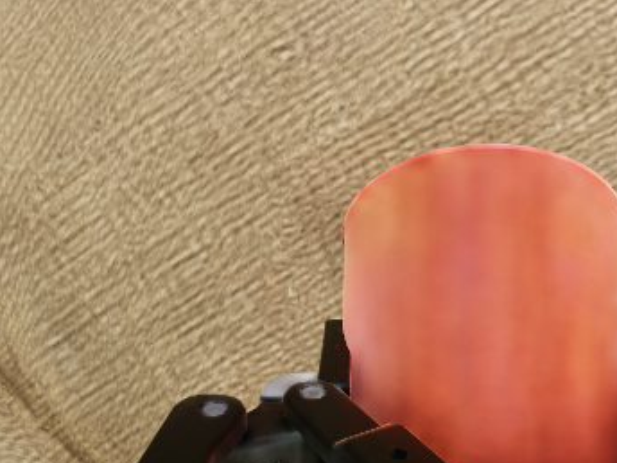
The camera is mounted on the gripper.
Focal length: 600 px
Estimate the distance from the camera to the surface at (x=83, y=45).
From where the picture was taken, the surface at (x=83, y=45) is about 24.2cm away.
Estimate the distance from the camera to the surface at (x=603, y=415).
From where the picture was taken, the surface at (x=603, y=415) is about 10.9cm away.
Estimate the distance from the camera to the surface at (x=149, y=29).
From where the picture was taken, the surface at (x=149, y=29) is about 23.5cm away.
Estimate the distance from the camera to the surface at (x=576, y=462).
From where the picture was taken, the surface at (x=576, y=462) is about 10.2cm away.
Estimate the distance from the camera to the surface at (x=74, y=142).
From where the picture was taken, the surface at (x=74, y=142) is about 24.9cm away.
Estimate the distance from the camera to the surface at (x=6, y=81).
From where the picture was taken, the surface at (x=6, y=81) is about 24.7cm away.
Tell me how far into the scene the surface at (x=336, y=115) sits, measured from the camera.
The depth of the surface at (x=336, y=115) is 22.8cm.
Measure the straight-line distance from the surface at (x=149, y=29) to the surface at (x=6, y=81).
The estimated distance from the surface at (x=6, y=81) to the surface at (x=149, y=29) is 6.0cm.
